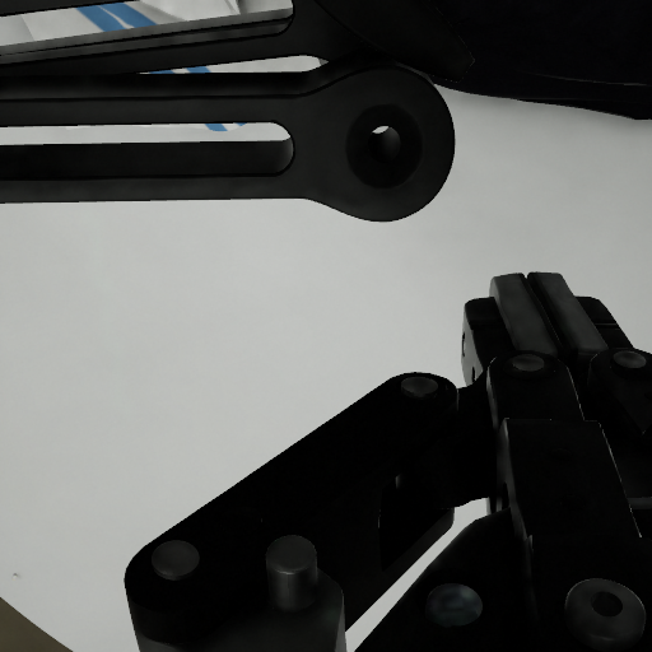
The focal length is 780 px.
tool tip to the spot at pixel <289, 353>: 26.3 centimetres.
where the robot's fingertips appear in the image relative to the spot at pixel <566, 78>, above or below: Below.
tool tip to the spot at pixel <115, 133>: 26.5 centimetres.
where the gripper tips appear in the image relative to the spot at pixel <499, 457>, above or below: Above.
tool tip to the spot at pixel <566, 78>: 21.4 centimetres.
